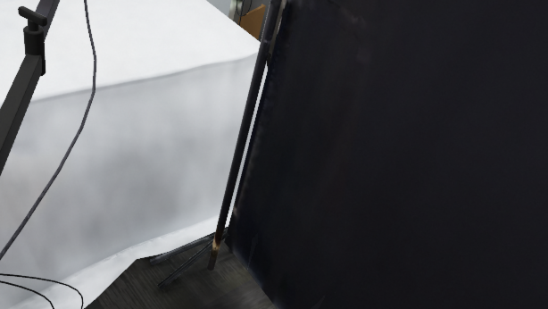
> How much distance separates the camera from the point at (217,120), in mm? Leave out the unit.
1678
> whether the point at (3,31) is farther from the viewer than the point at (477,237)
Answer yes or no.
Yes
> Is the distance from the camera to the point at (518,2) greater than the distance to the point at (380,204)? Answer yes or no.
No
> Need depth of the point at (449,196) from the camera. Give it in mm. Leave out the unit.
1048
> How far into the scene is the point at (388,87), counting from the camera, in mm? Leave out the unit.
1092
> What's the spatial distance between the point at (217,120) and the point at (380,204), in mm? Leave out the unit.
692
